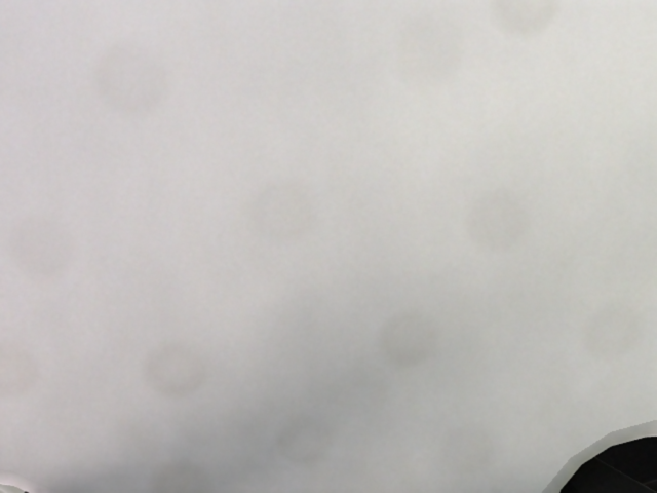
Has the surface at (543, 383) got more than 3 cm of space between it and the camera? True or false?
true

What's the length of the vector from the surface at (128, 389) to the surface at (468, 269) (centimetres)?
3.9 cm

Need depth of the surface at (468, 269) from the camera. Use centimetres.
6.0 cm

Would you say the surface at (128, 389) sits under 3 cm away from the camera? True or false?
false

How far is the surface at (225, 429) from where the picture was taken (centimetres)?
6.4 cm

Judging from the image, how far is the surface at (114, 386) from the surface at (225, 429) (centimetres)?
1.3 cm

